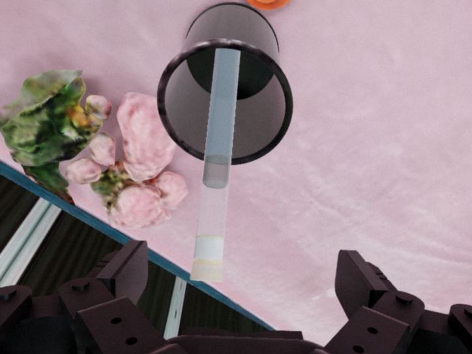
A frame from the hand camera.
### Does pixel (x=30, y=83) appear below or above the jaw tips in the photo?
above

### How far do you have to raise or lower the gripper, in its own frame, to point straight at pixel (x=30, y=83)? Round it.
4 inches up

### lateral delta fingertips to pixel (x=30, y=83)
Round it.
7 inches left

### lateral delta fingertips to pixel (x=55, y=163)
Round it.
8 inches left

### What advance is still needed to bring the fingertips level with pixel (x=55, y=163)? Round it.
about 8 inches

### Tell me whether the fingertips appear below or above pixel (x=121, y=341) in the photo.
above

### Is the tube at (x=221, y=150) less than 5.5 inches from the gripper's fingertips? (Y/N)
Y

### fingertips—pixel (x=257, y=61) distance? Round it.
about 8 inches

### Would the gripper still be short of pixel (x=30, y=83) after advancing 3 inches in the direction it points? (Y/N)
Y

